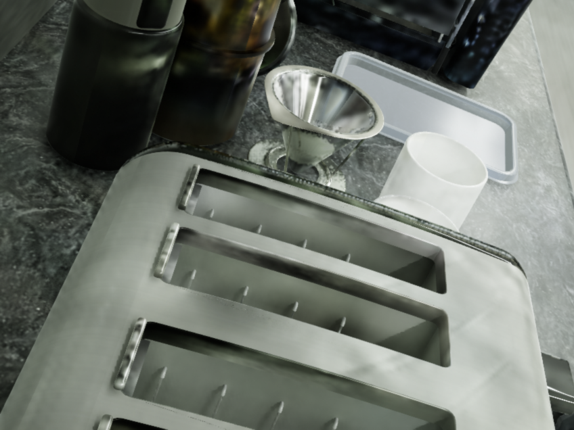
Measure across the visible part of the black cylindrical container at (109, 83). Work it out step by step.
Physical span ≈ 8.2 cm
Opposite edges: (58, 68), (161, 99)
Span in pixels = √((161 - 58)² + (99 - 68)²) = 108 px
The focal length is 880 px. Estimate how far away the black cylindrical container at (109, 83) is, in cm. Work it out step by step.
Depth = focal length · physical span / span in pixels = 880 · 8.2 / 108 = 66.8 cm
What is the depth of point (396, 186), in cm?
75.7
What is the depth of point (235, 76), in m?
0.766
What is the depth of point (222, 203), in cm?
47.0
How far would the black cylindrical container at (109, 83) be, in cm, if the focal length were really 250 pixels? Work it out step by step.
Depth = focal length · physical span / span in pixels = 250 · 8.2 / 108 = 19.0 cm
